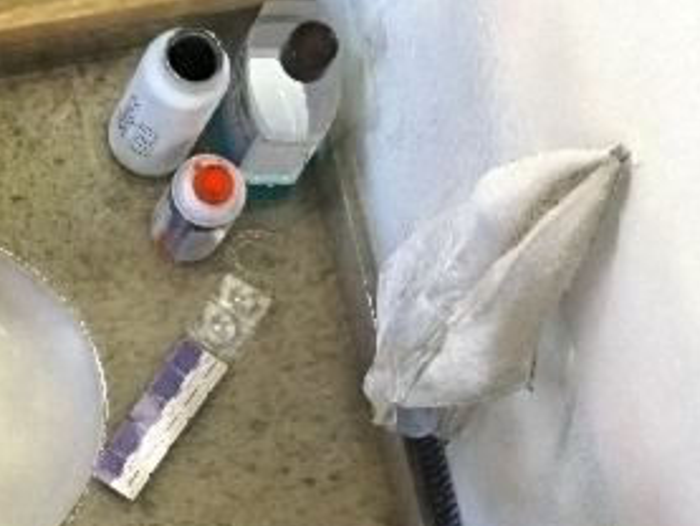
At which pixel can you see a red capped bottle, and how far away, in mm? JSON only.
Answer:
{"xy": [183, 226], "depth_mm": 3601}

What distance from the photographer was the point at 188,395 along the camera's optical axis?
365.6 cm

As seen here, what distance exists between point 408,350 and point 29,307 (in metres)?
0.530

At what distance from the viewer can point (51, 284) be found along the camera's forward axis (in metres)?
3.666

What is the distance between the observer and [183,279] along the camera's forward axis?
3691 mm

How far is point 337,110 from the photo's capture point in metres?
3.678

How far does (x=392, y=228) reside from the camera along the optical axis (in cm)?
359.2

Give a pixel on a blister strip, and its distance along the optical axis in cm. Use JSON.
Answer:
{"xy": [137, 451], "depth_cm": 363.8}

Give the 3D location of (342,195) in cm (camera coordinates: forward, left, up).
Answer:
(366.5, 0.7, 5.8)

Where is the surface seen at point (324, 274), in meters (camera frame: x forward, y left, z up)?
(3.719, 0.022, -0.010)

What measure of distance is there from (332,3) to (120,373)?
36.8 centimetres

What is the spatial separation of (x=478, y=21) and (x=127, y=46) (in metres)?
0.557

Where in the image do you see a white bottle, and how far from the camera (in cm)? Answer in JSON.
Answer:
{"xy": [170, 61], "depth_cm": 360.3}

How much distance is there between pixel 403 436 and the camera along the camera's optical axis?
3.616 metres

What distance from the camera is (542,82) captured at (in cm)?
312.2

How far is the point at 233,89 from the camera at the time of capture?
362.5cm

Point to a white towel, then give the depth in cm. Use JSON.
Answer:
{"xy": [461, 299], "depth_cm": 320.2}

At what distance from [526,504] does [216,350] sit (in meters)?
0.435
